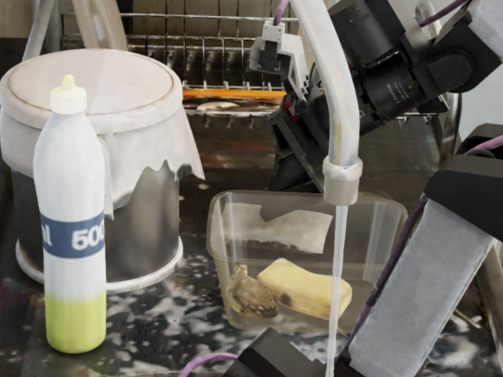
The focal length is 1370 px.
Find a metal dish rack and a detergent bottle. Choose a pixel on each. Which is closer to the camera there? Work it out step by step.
Metal dish rack: pixel (203, 48), depth ≈ 174.9 cm
Detergent bottle: pixel (78, 268), depth ≈ 121.8 cm
Compare the depths: 121.8 < 174.9
Closer to the camera: detergent bottle
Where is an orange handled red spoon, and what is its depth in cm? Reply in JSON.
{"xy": [197, 95], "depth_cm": 153.1}
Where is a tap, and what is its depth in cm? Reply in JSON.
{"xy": [340, 98], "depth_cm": 94.2}
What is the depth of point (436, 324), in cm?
103.1
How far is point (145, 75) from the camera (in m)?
1.339
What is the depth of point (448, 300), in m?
1.016
